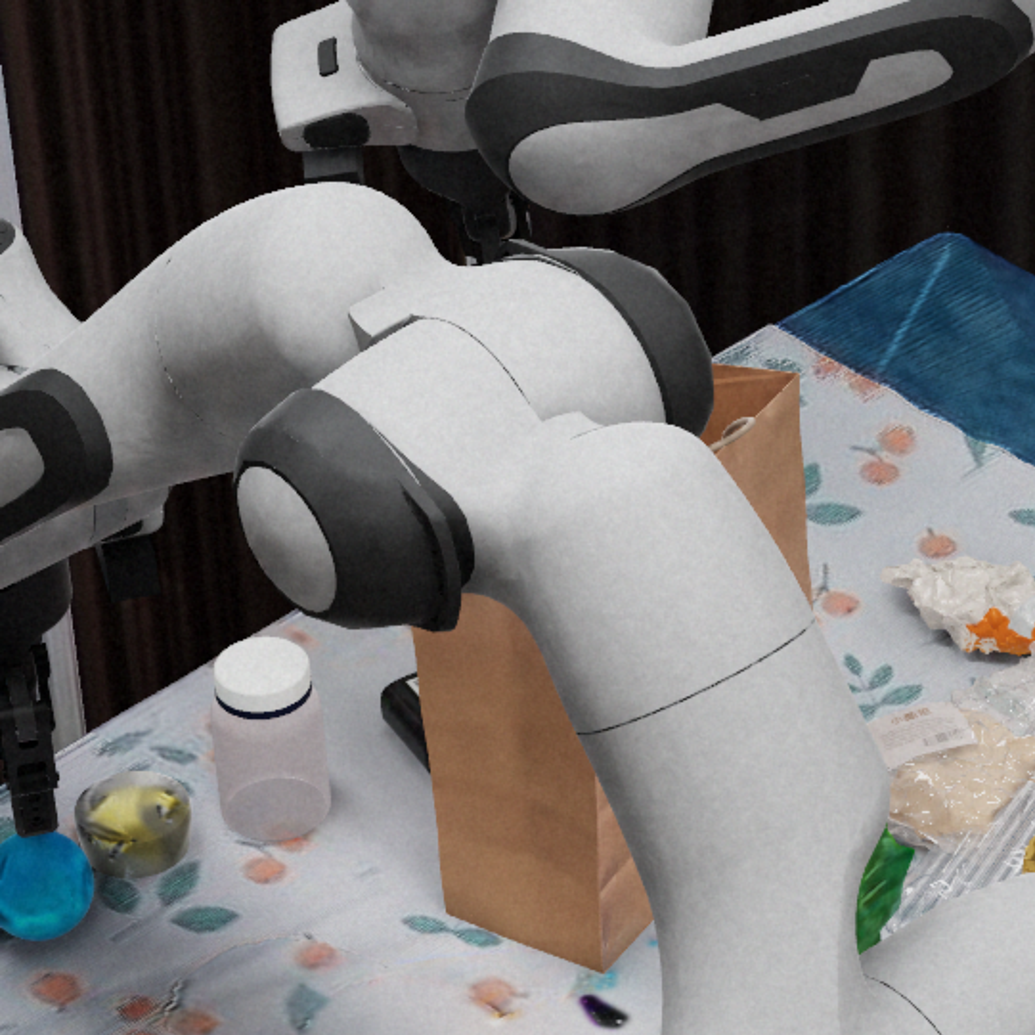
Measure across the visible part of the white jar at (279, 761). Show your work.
Actual size ≈ 5.9 cm
Edges: (216, 768), (326, 757)
Size in the image = √((326 - 216)² + (768 - 757)²) = 111 px
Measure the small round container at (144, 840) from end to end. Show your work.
Actual size ≈ 6.2 cm
Edges: (75, 824), (190, 824)
Size in the image = 190 - 75 = 115 px
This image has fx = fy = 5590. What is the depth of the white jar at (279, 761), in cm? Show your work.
Depth = focal length × actual size / size in the image = 5590 × 5.9 / 111 = 297.1 cm
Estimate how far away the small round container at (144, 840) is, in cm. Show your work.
Depth = focal length × actual size / size in the image = 5590 × 6.2 / 115 = 301.4 cm
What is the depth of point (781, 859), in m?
2.264
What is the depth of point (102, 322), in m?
2.483
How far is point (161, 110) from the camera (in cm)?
323.8
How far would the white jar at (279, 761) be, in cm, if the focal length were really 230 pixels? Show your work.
Depth = focal length × actual size / size in the image = 230 × 5.9 / 111 = 12.2 cm
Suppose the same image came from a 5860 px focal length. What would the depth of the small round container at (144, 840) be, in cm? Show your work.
Depth = focal length × actual size / size in the image = 5860 × 6.2 / 115 = 315.9 cm
